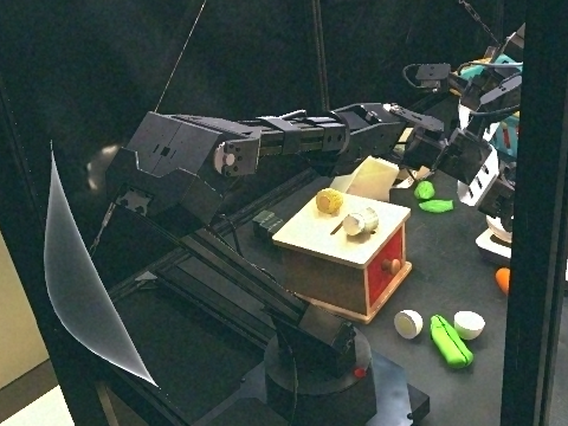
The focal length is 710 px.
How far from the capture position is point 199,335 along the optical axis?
1048 millimetres

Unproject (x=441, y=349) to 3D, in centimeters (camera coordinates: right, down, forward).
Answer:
(20.7, 17.9, 94.7)

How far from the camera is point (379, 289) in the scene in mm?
1050

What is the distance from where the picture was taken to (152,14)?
1.038 metres

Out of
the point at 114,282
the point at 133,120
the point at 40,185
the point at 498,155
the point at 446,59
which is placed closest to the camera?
the point at 40,185

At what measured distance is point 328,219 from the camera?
106.3 cm

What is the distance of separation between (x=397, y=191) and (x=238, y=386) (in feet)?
1.726

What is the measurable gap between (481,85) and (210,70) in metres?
0.419

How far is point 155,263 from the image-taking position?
46.51 inches

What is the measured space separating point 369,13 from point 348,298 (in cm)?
62.2

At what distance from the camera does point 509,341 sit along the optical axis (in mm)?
381

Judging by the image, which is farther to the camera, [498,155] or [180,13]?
[498,155]

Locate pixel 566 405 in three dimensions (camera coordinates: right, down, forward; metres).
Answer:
(0.336, 0.229, 0.868)

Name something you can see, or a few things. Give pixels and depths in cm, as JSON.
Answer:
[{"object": "pea pod", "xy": [450, 331], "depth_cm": 95.9}]

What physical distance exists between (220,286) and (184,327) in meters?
0.100

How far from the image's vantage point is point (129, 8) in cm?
100.9

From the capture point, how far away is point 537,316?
1.175 ft

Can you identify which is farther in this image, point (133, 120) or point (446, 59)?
point (446, 59)
